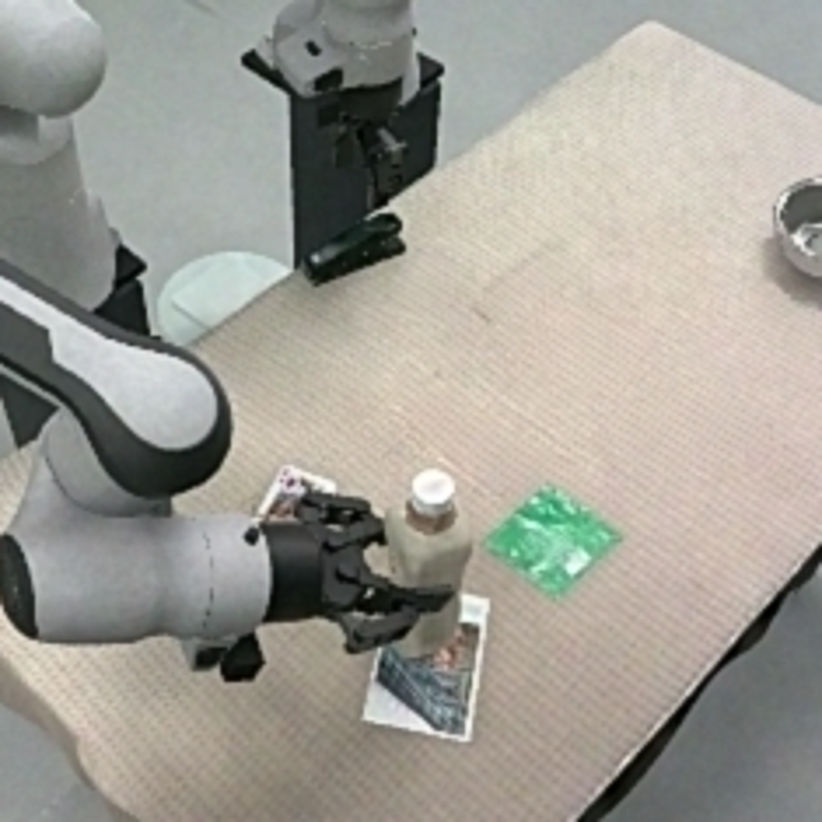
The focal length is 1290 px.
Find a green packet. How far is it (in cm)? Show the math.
Pixel: (554, 561)
Opposite edges: (519, 507), (585, 573)
Span in pixels = √((585 − 519)² + (573 − 507)²) = 93 px
Actual span ≈ 8.8 cm
Depth = focal length × actual span ÷ span in pixels = 1290 × 8.8 ÷ 93 = 122.1 cm
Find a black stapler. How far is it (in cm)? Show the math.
Pixel: (337, 264)
Opposite edges: (301, 269), (401, 229)
Span in pixels = √((401 − 301)² + (269 − 229)²) = 108 px
Actual span ≈ 12.0 cm
Depth = focal length × actual span ÷ span in pixels = 1290 × 12.0 ÷ 108 = 143.3 cm
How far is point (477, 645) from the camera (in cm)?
113.3
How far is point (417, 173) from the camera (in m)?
1.737
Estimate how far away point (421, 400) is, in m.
1.315
